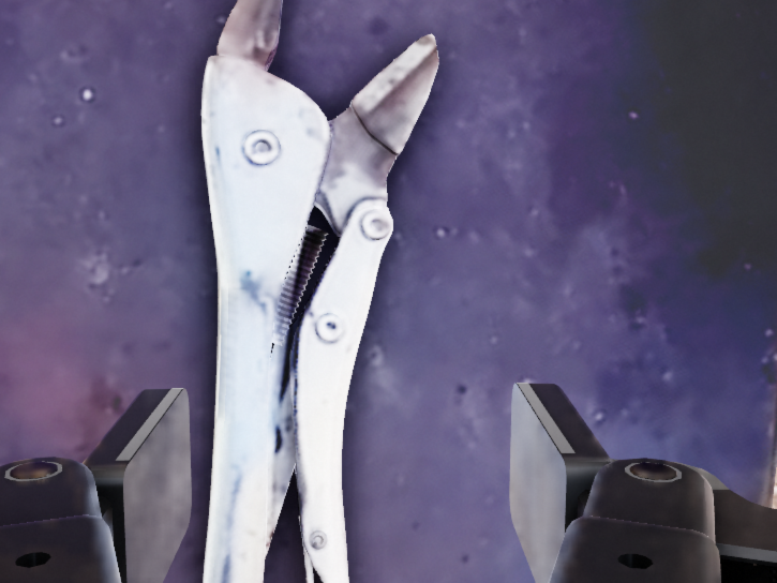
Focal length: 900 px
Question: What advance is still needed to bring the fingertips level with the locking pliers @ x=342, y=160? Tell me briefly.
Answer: The locking pliers: 4.7 in.

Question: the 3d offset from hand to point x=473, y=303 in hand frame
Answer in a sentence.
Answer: Point x=473, y=303 is 1.3 in right, 0.0 in up and 4.9 in forward.

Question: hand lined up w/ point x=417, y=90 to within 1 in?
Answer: No.

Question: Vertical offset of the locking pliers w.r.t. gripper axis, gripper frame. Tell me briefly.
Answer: 1.7 in up in the wrist view.

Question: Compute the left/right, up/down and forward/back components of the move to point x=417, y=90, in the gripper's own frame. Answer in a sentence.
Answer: The fingertips will meet point x=417, y=90 after a gripper-frame move of 0.7 in right, 2.4 in up and 4.9 in forward.

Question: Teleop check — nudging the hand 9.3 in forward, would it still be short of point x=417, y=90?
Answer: No.

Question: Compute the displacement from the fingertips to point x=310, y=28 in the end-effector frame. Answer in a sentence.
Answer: Move the gripper 0.6 in left, 3.2 in up and 5.5 in forward.

